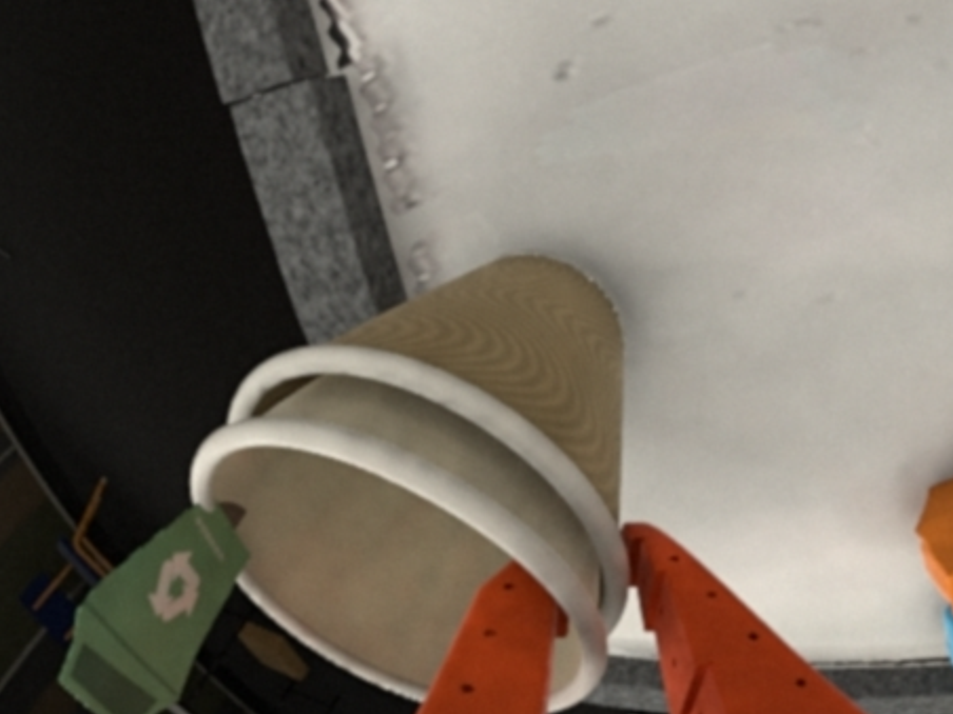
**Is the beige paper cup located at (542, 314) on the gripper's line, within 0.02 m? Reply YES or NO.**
NO

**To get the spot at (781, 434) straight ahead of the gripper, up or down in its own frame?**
down

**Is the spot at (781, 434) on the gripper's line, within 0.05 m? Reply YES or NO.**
NO

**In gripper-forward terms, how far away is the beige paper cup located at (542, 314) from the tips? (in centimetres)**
2.5 cm

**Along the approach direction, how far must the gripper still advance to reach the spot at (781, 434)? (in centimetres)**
5.9 cm

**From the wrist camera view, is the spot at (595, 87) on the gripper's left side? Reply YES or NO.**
NO

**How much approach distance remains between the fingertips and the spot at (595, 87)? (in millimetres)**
60 mm

